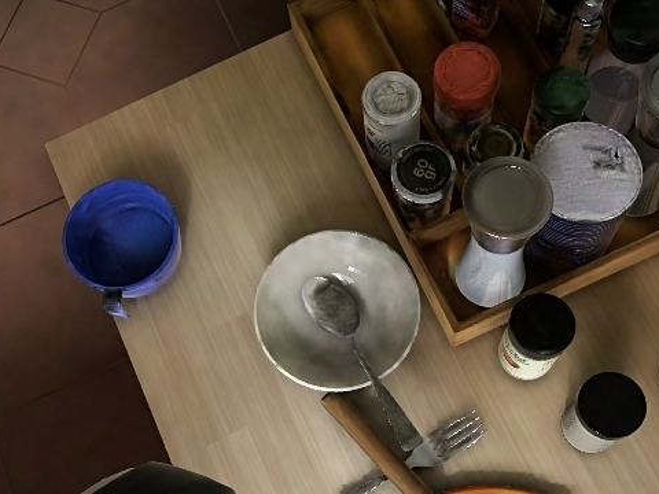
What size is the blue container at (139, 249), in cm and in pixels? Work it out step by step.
True size ≈ 10.7 cm
Opposite edges: (82, 281), (166, 197)
Apparent size = √((166 - 82)² + (281 - 197)²) = 119 px
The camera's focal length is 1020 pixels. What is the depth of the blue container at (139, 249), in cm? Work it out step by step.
Distance = focal length · true size / apparent size = 1020 · 10.7 / 119 = 91.7 cm
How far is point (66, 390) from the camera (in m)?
1.90
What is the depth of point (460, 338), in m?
0.88
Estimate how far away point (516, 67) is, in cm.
97.0
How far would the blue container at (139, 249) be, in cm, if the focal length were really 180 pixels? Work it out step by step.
Distance = focal length · true size / apparent size = 180 · 10.7 / 119 = 16.2 cm
